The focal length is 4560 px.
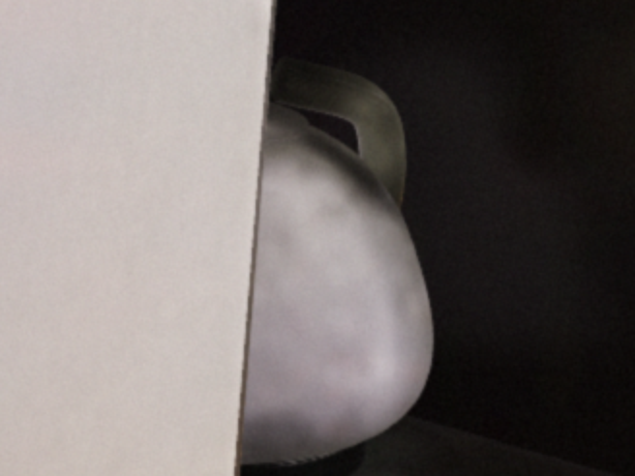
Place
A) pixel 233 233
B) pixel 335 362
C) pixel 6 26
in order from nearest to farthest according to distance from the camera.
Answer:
pixel 6 26 < pixel 233 233 < pixel 335 362

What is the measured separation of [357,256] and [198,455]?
26.0 cm

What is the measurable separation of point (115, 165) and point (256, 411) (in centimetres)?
28.5

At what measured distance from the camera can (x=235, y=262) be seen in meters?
0.91

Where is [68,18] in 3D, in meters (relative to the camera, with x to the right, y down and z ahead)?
(-0.047, -0.041, 0.855)

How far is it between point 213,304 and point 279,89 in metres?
0.29

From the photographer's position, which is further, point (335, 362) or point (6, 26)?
point (335, 362)

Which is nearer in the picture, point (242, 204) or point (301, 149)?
point (242, 204)

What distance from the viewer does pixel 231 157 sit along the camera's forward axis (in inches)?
35.56

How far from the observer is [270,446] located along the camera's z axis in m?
1.16

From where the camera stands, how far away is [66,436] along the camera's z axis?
882 mm

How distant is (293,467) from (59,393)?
30.9 cm

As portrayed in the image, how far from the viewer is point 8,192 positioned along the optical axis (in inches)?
33.55

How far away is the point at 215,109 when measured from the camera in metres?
0.90

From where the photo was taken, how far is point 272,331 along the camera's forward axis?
1153 mm

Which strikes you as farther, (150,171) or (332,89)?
(332,89)

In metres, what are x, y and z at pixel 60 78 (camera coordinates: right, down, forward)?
(-0.048, -0.030, 0.857)

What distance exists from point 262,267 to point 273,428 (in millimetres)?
41

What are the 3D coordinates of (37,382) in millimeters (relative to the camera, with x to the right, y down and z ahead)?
(-53, 28, 871)

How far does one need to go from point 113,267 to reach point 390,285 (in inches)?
11.98

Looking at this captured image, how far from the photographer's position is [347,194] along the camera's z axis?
1180 millimetres

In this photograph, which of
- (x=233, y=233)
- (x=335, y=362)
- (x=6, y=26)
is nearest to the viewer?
(x=6, y=26)

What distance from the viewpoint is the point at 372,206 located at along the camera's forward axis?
46.68 inches
